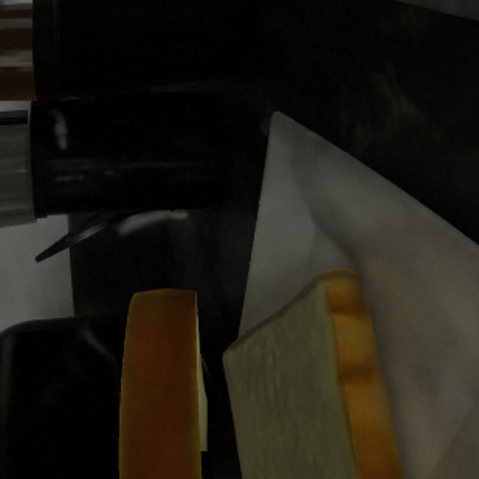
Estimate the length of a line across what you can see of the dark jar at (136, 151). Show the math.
Real span ≈ 12.6 cm
Opposite edges: (31, 158), (222, 146)
Span in pixels = √((222 − 31)² + (158 − 146)²) = 191 px
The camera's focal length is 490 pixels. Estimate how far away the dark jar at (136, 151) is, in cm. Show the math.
Distance = focal length × real span ÷ span in pixels = 490 × 12.6 ÷ 191 = 32.3 cm
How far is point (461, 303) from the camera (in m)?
0.116
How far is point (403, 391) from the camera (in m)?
0.148
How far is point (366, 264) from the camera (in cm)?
16.5
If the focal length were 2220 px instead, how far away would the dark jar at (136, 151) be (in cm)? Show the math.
Distance = focal length × real span ÷ span in pixels = 2220 × 12.6 ÷ 191 = 146.5 cm
